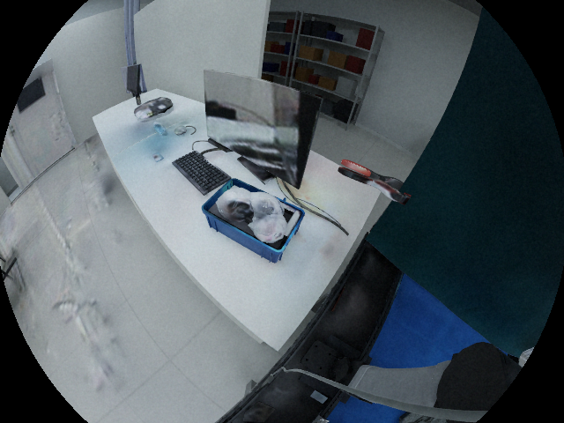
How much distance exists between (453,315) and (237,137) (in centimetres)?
106.0

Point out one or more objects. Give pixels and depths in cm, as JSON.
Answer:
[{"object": "screen", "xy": [262, 138], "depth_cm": 64.0}, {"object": "keyboard", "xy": [205, 170], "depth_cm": 75.8}]

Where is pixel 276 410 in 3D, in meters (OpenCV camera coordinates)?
(-0.013, 0.456, 0.289)

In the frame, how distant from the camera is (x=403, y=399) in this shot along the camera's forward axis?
114 mm

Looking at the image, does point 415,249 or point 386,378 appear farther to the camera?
point 415,249

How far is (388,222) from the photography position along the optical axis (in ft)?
1.763

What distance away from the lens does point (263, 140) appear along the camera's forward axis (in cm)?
64.0

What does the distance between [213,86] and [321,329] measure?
0.877 metres

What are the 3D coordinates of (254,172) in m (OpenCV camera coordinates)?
(-0.114, -0.161, 0.794)

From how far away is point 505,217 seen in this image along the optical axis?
10.64 inches

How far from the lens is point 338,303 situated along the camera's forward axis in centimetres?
48.8

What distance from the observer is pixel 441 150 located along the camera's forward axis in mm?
343

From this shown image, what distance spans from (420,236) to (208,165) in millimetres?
823

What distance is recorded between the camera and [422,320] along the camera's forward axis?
453 millimetres

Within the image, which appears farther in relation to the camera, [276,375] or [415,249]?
[415,249]

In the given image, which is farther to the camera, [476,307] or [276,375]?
[476,307]

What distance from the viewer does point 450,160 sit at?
0.337m

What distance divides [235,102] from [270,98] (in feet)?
0.532
